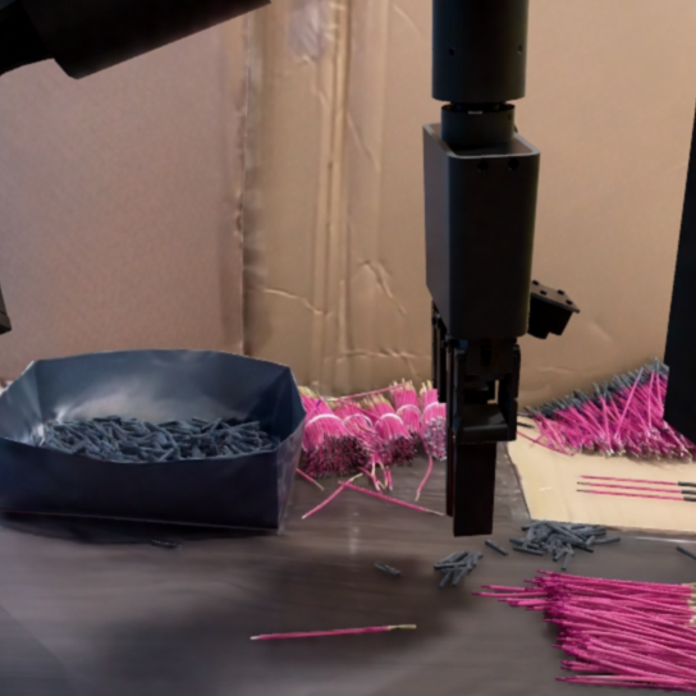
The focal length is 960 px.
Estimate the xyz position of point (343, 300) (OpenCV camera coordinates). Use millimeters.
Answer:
(-4, -44, 890)

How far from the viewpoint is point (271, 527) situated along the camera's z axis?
2.137 ft

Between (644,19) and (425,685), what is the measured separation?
0.60 meters

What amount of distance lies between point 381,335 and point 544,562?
321mm

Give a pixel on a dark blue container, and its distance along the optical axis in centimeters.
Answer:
[215,498], 64.0 centimeters

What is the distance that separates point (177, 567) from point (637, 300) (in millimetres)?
482

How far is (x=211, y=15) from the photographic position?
0.41 m

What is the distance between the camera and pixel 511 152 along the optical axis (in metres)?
0.46

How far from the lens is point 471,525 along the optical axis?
568 mm

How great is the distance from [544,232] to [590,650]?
441 mm

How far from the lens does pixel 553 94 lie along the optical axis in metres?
0.84

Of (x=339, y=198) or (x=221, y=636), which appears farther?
(x=339, y=198)

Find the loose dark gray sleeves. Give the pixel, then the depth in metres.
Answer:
(555, 541), 0.651 metres

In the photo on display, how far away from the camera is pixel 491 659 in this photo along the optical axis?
20.52 inches

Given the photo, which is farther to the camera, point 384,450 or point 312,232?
point 312,232

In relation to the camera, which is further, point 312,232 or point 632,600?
point 312,232

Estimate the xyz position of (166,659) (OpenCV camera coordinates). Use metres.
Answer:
(-0.096, 0.166, 0.510)

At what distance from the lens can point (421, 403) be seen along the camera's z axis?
85.9 centimetres

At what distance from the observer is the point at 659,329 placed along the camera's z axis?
0.86 m
